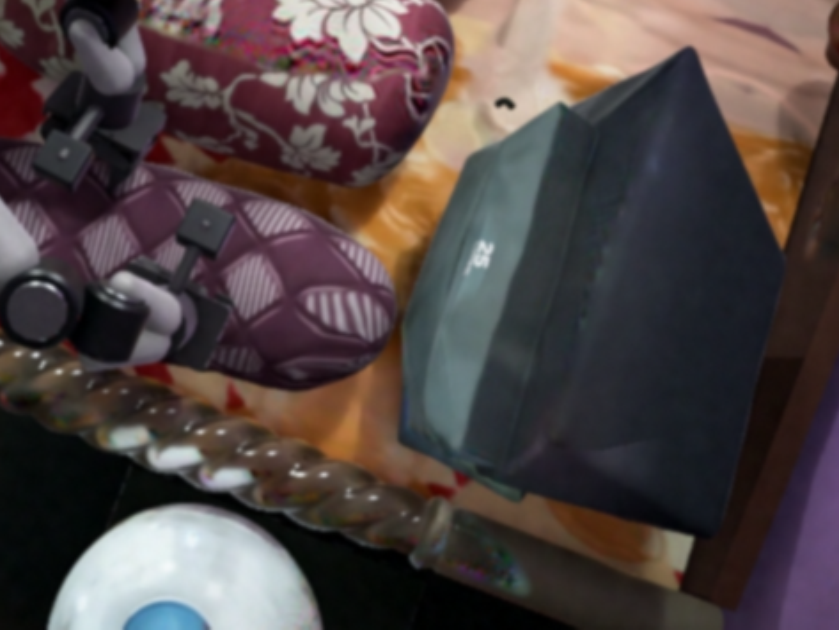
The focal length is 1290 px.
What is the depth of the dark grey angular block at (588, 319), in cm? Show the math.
Physical span ≈ 38.5 cm
Endpoints: (544, 496), (651, 67)
Span in the image = √((651 − 544)² + (496 − 67)²) = 442 px
Distance = focal length × physical span / span in the image = 1290 × 38.5 / 442 = 112.4 cm
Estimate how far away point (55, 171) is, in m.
1.134
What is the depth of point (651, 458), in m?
1.080
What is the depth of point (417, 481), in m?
1.327
